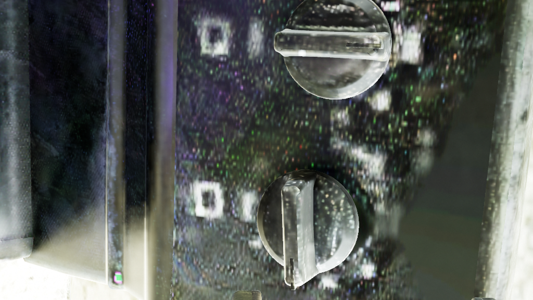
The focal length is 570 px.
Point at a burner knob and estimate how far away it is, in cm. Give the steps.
Pixel: (359, 46)
Edges: (274, 49), (391, 49)
Apparent span = 391 - 274 = 117 px
Physical span ≈ 4.5 cm
Distance from the camera = focal length * physical span / apparent span = 570 * 4.5 / 117 = 21.9 cm
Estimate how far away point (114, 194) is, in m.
0.323
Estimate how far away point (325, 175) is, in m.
0.233
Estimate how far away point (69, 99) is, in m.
0.333
